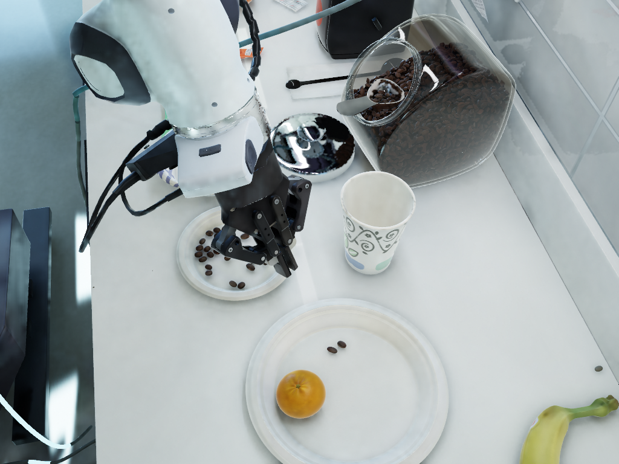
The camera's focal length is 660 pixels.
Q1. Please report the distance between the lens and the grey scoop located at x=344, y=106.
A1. 85.7 cm

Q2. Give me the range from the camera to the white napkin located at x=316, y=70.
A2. 108.5 cm

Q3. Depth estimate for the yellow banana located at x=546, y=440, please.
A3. 68.6 cm

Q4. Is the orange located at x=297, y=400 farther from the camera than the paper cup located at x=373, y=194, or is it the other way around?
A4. the paper cup

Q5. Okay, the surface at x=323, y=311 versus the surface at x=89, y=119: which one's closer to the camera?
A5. the surface at x=323, y=311

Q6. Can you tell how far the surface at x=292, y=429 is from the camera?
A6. 71.5 cm

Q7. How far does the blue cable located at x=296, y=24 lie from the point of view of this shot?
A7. 90.3 cm

